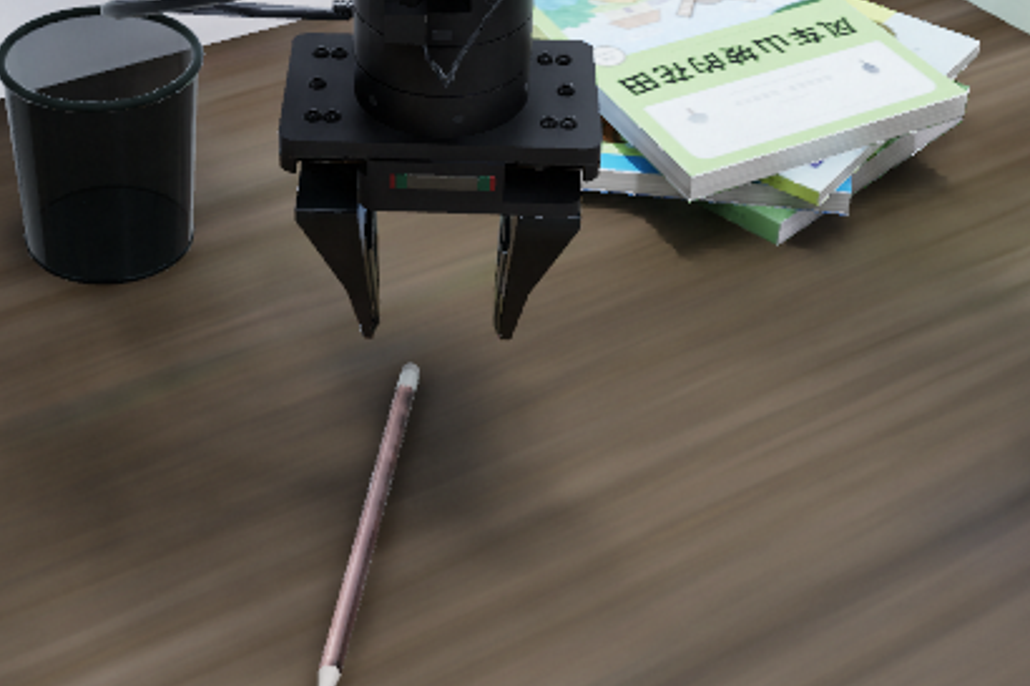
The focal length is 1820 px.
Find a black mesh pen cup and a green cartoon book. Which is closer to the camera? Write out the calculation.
Black mesh pen cup: pixel (91, 104), depth: about 74.6 cm
Green cartoon book: pixel (709, 76), depth: about 86.9 cm
Depths: 74.6 < 86.9
Closer: black mesh pen cup
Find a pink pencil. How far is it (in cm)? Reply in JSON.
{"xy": [345, 616], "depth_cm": 63.0}
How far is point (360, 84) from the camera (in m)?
0.58
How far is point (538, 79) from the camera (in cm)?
59.7
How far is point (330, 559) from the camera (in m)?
0.66
